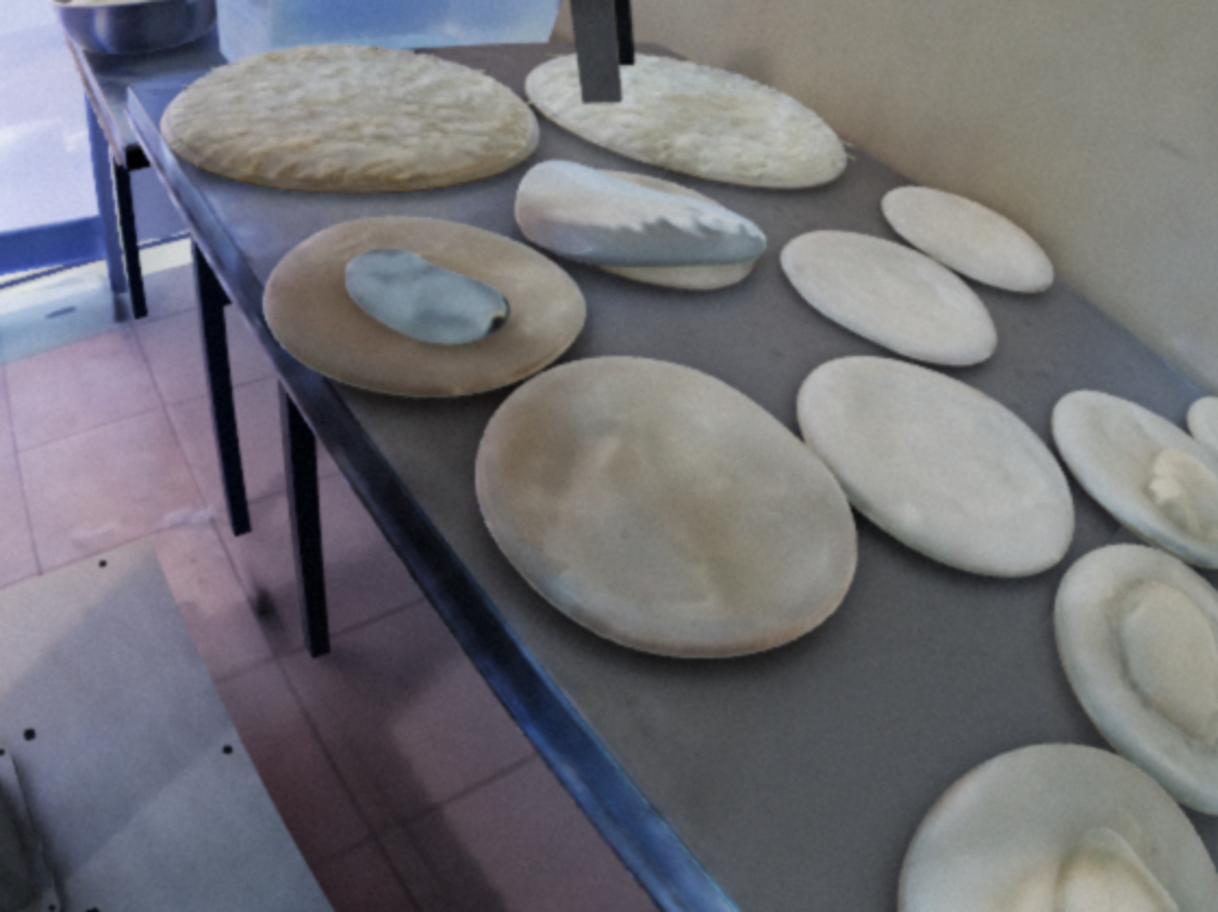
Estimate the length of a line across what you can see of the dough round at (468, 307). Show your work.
Real size: about 15.3 cm
Edge pixels: (262, 307), (586, 307)
Apparent size = 586 - 262 = 324 px
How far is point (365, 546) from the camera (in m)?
1.279
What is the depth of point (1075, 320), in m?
0.546
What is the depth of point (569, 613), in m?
0.266
